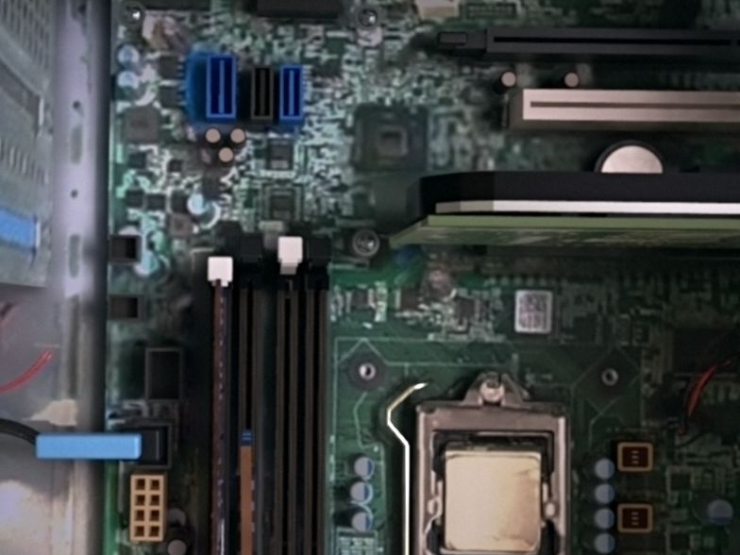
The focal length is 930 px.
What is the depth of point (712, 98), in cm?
27.4
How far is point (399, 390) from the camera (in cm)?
28.7
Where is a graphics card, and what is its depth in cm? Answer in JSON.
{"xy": [498, 210], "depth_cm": 21.8}
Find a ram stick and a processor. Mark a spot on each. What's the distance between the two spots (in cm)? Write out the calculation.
Ram stick: at (250, 546), depth ≈ 12.9 cm
Processor: at (498, 506), depth ≈ 27.9 cm
Offset across the image ≈ 7.9 cm
Depth offset = 27.9 − 12.9 = 15.0 cm
Distance = √(offset across the image² + depth offset²) = √(7.9² + 15.0²) = 17.0 cm
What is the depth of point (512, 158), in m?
0.289
